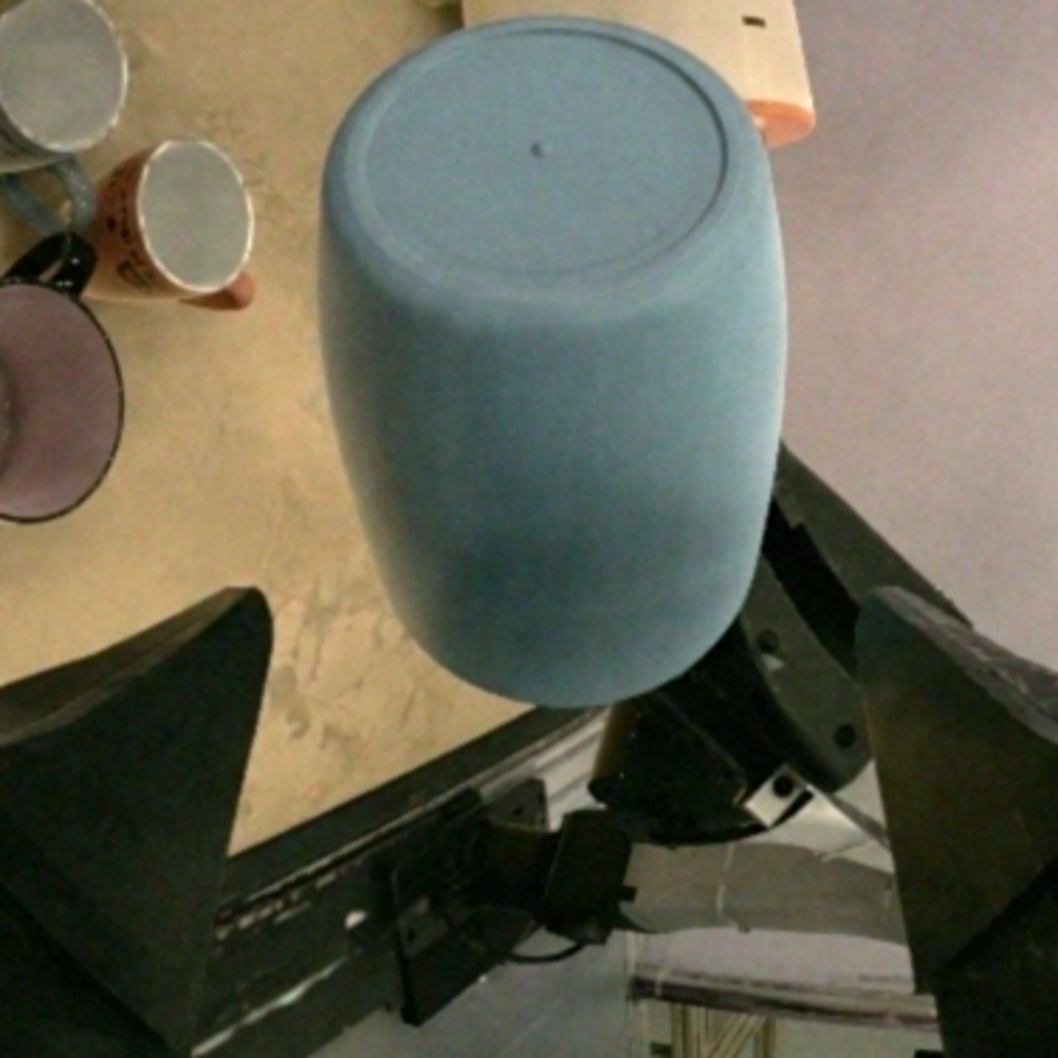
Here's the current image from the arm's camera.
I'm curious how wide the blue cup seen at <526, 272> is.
roughly 6.0 cm

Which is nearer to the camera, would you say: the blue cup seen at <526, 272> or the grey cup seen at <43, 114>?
the blue cup

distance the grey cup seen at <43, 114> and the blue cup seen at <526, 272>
roughly 39.2 cm

